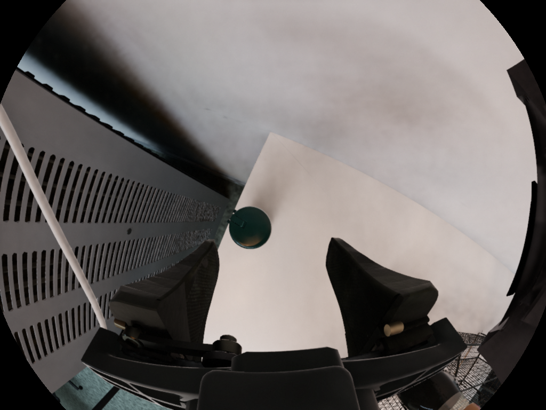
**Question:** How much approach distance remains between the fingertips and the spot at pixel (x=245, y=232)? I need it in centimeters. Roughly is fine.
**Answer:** Close to 4 cm.

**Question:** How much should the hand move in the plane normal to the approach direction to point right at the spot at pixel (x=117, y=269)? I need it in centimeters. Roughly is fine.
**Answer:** Move the gripper 28 cm to the left and 14 cm down.

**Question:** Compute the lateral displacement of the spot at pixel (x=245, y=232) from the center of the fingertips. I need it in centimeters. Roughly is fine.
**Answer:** From here, 2 cm to the left.

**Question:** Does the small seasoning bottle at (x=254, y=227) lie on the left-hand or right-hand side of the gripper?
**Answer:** Hmm, left.

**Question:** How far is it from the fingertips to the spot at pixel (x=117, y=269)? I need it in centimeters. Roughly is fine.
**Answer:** I'd put it at 33 cm.

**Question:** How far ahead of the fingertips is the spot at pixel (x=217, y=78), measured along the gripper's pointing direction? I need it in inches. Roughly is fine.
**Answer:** 5 in more.

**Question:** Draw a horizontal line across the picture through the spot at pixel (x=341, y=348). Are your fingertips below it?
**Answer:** No.

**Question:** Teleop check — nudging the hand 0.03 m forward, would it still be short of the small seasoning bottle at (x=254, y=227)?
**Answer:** yes

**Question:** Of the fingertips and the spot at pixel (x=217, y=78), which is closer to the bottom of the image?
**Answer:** The fingertips are closer to the bottom edge than the spot at pixel (x=217, y=78).

